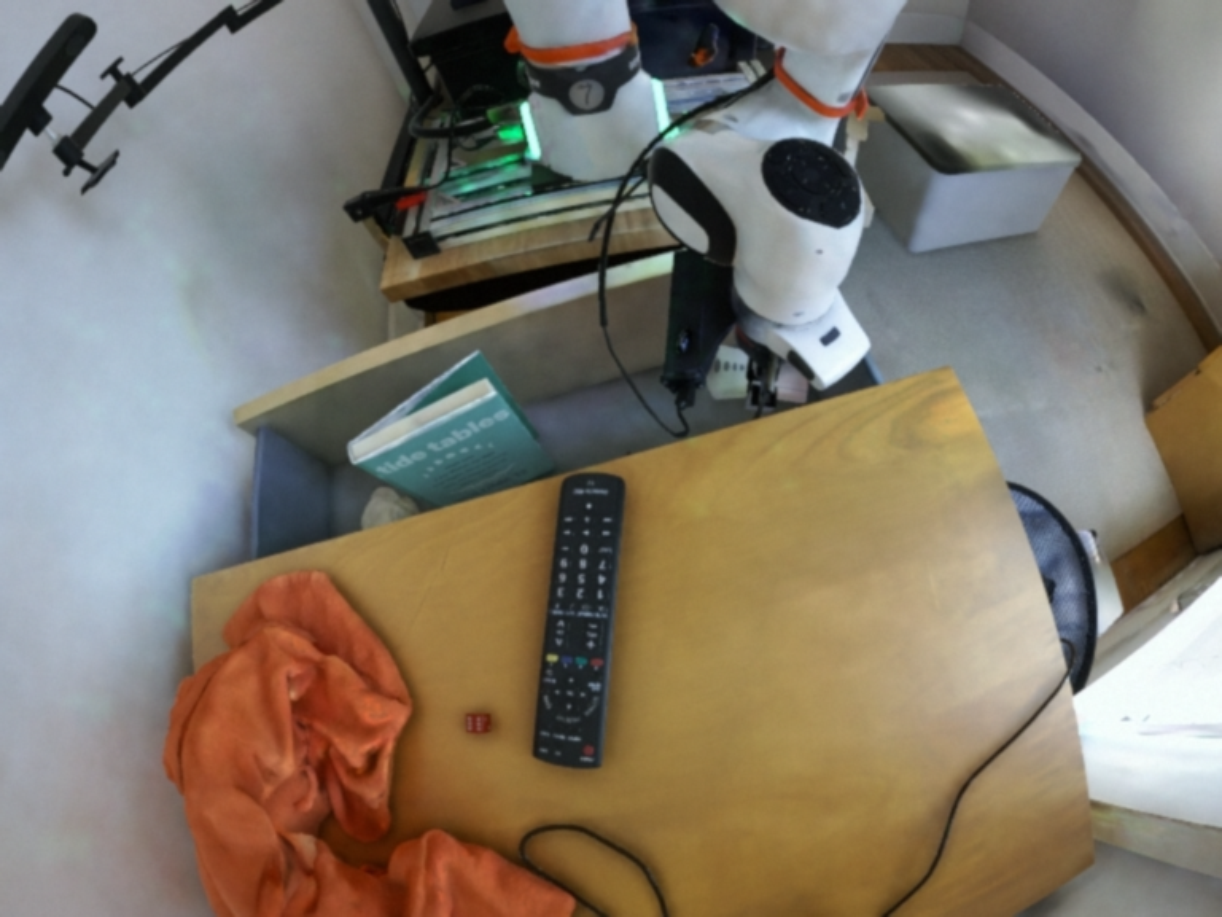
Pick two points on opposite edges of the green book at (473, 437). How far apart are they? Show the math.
Physical size ~ 16.5 cm
Opposite edges: (401, 490), (518, 406)
Apparent size = sqrt((518 - 401)**2 + (490 - 406)**2) = 144 px
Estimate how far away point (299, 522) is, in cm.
63.7
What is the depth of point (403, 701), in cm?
35.9
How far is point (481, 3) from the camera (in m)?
0.555
